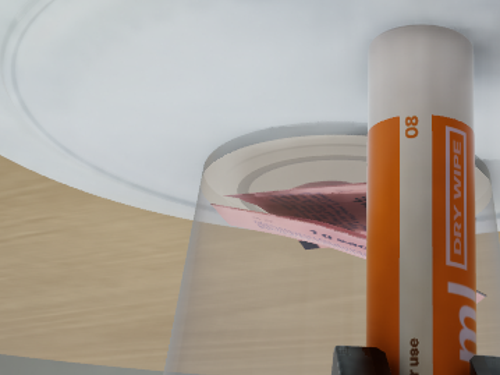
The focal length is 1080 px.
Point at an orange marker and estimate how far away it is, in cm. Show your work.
Location: (433, 351)
Endpoints: (366, 257), (475, 257)
Span in the image = 475 - 366 = 109 px
True span ~ 1.7 cm
Depth = focal length * true span / span in the image = 1080 * 1.7 / 109 = 16.8 cm
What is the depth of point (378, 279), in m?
0.168
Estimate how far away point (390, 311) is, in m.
0.164
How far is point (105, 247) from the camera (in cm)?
33.9
